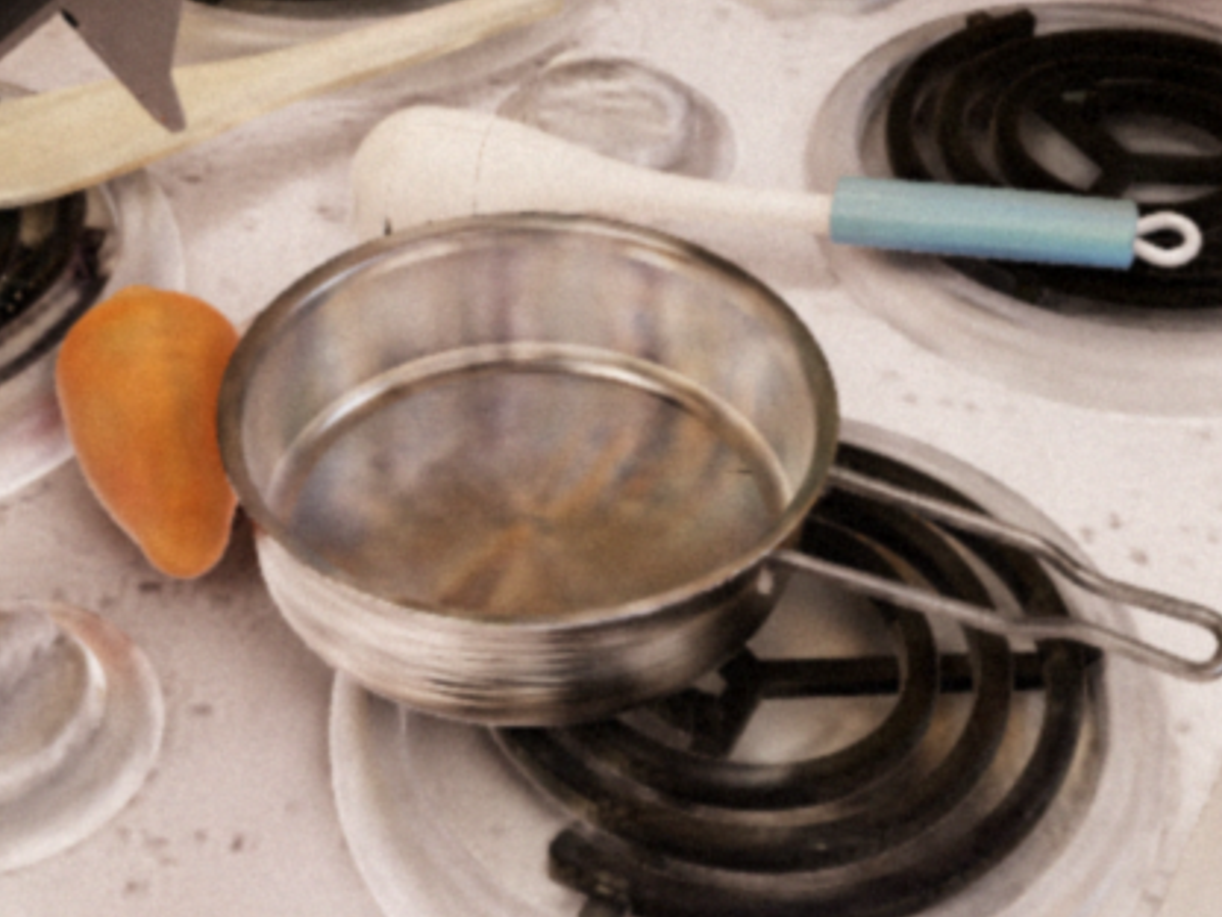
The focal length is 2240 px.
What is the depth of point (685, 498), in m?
0.376
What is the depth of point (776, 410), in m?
0.376
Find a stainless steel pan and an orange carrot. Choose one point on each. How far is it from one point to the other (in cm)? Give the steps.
Stainless steel pan: at (591, 545), depth: about 36.6 cm
Orange carrot: at (154, 360), depth: about 37.7 cm
Difference in the image plane: about 8.0 cm
Depth difference = 37.7 - 36.6 = 1.1 cm
Distance = sqrt(difference in the image plane^2 + depth difference^2) = sqrt(8.0^2 + 1.1^2) = 8.1 cm
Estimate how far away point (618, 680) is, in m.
0.329
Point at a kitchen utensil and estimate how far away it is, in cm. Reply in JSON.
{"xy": [398, 160], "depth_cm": 44.3}
